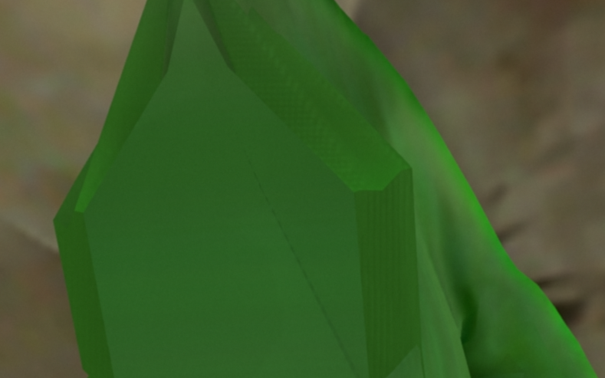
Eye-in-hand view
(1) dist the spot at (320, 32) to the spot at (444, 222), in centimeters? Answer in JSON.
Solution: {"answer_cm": 3.4}
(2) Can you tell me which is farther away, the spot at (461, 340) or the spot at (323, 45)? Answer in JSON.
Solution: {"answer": "spot at (461, 340)"}
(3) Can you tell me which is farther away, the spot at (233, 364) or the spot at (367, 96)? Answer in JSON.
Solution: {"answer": "spot at (367, 96)"}
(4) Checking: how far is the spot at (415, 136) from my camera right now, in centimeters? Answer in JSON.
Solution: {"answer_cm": 8.7}
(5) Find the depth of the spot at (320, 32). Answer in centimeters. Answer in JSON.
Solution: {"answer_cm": 6.7}
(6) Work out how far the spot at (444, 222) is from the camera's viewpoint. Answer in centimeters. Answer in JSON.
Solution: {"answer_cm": 8.9}
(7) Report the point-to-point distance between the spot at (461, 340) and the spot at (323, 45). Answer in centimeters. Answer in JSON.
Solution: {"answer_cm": 4.8}
